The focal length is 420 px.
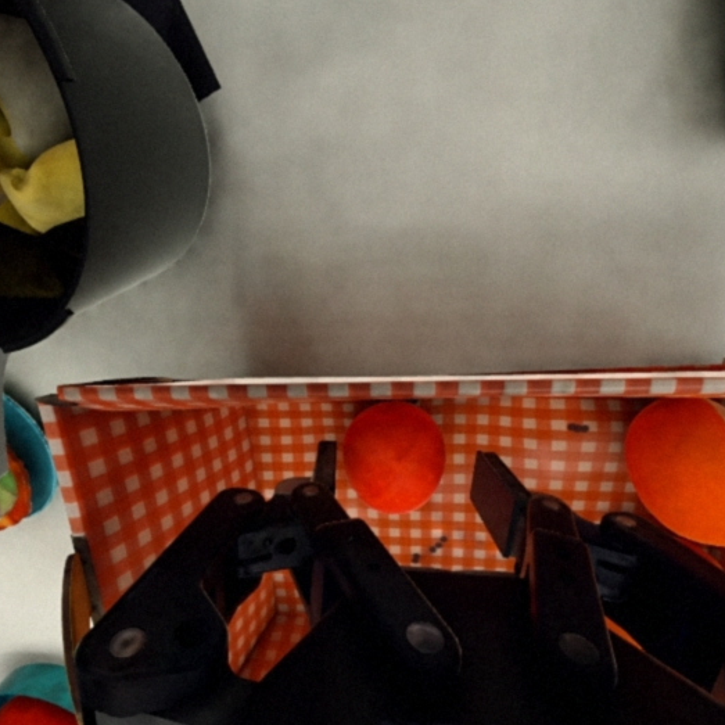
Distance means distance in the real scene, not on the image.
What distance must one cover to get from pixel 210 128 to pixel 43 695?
38.8 centimetres

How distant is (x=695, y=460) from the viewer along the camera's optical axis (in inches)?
5.60

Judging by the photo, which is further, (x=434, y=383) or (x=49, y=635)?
(x=49, y=635)

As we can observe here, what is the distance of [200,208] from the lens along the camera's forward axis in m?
0.17

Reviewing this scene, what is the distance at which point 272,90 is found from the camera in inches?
6.69

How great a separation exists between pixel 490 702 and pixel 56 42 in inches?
5.96

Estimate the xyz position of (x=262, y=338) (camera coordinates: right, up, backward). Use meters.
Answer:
(-0.049, 0.011, -0.204)

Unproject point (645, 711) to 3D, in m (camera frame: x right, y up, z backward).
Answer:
(0.045, -0.056, -0.067)

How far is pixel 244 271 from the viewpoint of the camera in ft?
0.64

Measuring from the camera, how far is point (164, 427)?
15.5 centimetres

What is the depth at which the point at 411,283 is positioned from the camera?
19.0 cm

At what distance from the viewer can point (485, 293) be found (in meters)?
0.19

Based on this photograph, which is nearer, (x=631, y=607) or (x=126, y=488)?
(x=631, y=607)

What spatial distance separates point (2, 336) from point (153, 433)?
5.6cm

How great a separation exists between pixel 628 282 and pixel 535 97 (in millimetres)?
81

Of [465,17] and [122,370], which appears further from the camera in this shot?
[122,370]

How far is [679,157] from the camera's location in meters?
0.17
